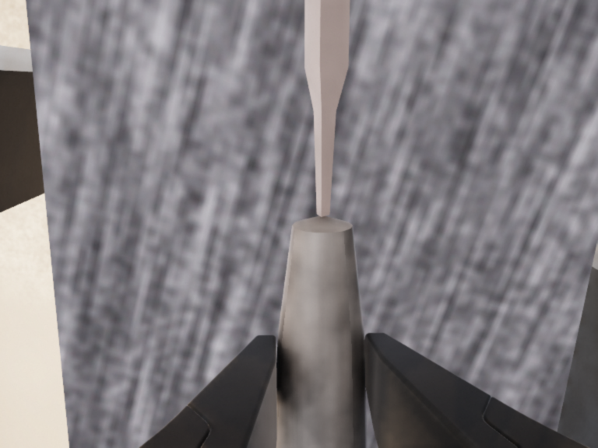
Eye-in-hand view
Looking through the camera, the point at column 525, row 442 is about 6.1 cm away.
The point at column 434, row 395 appears at a camera distance of 7.5 cm.
Of the point at column 325, row 88 and the point at column 578, row 348, the camera is farther from the point at column 578, row 348.
